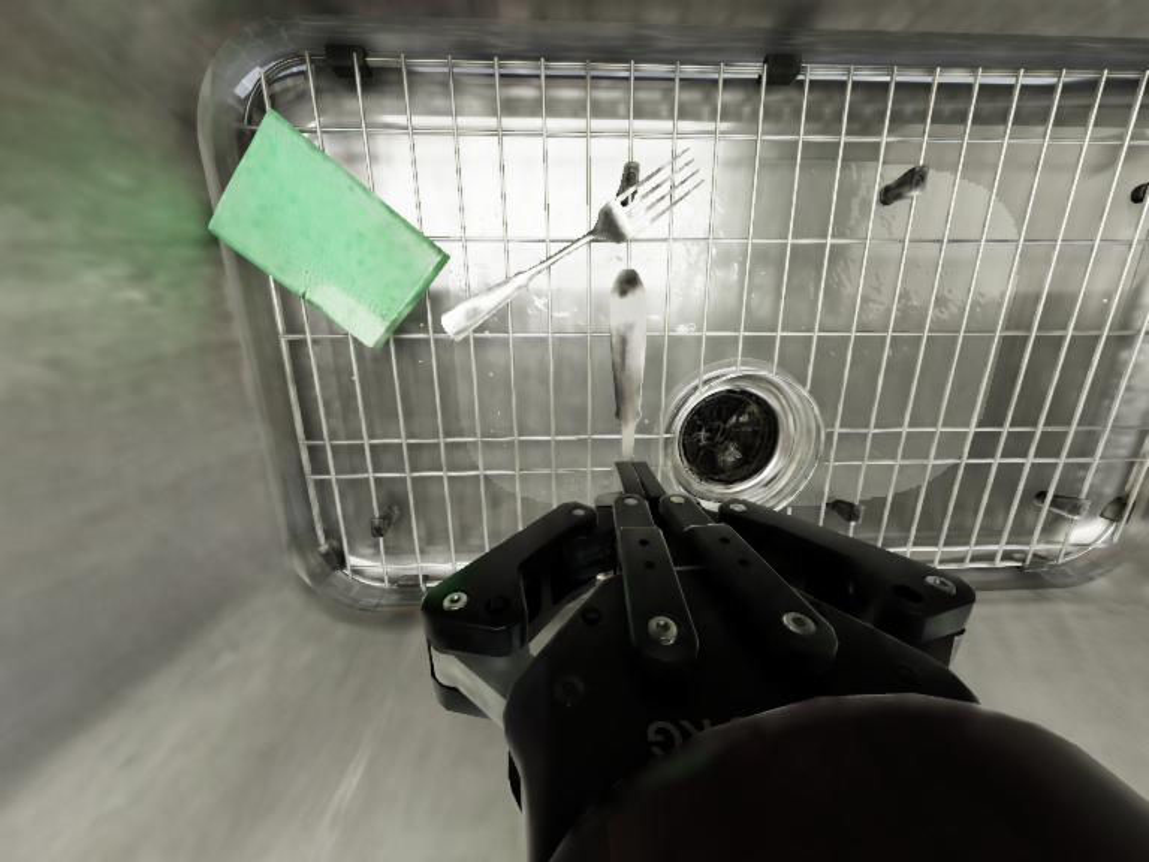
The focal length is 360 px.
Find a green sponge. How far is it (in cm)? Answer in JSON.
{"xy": [377, 280], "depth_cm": 22.2}
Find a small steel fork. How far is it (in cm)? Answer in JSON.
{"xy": [611, 217], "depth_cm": 23.2}
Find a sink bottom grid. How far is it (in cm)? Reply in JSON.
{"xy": [835, 322], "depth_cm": 27.6}
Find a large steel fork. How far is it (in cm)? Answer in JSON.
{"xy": [632, 332], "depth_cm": 16.9}
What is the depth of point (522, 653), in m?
0.08
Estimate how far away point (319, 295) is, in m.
0.22
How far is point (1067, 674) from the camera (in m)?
0.23
